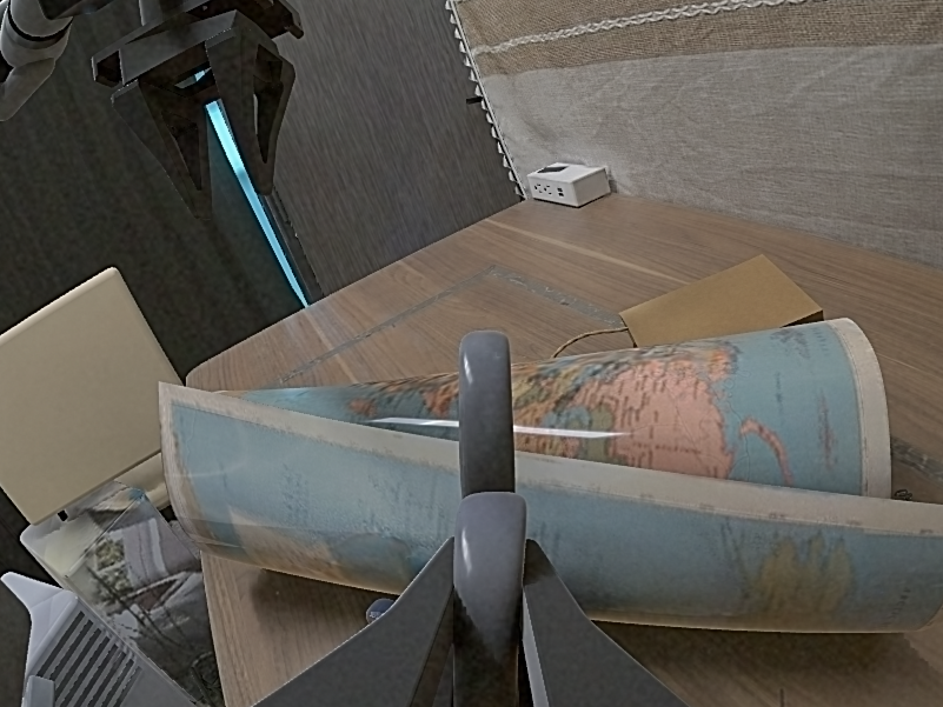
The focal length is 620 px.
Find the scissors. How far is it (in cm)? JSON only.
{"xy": [486, 682], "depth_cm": 8.3}
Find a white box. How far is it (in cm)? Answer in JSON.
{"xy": [569, 186], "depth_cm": 93.8}
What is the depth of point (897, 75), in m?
0.44
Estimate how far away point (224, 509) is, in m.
0.35
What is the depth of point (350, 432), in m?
0.29
